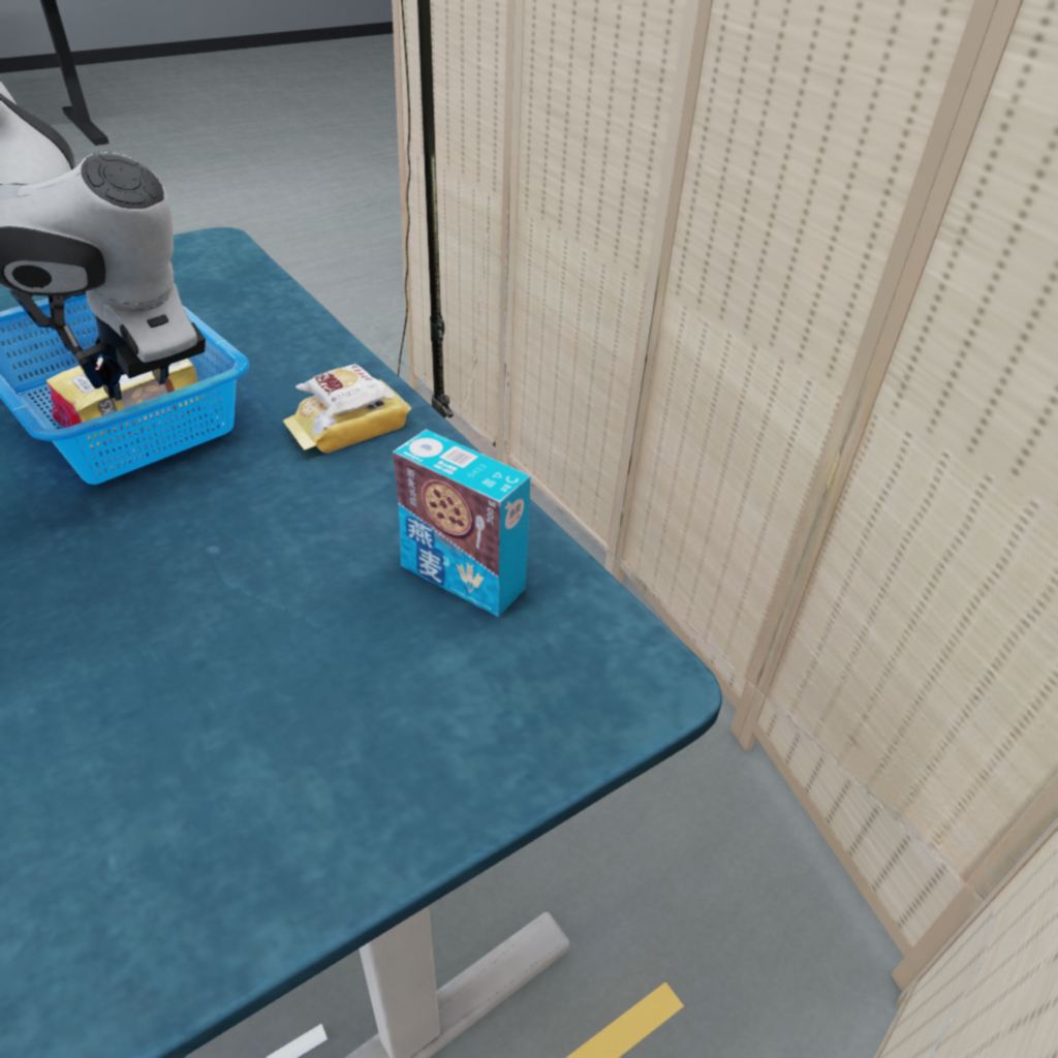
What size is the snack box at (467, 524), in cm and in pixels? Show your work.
True size ≈ 15.0 cm
Opposite edges: (397, 494), (526, 551)
Apparent size = √((526 − 397)² + (551 − 494)²) = 141 px
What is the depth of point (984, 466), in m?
1.001
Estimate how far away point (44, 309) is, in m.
1.162
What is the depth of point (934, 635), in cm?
113.7
